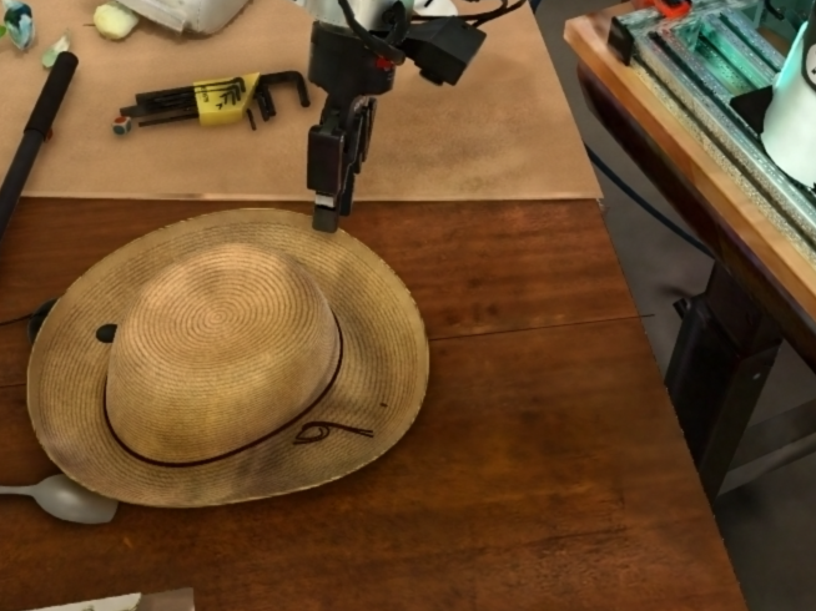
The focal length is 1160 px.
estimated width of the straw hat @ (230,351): 0.337 metres.
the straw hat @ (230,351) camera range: 0.890 metres.
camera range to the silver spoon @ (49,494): 0.908 metres.
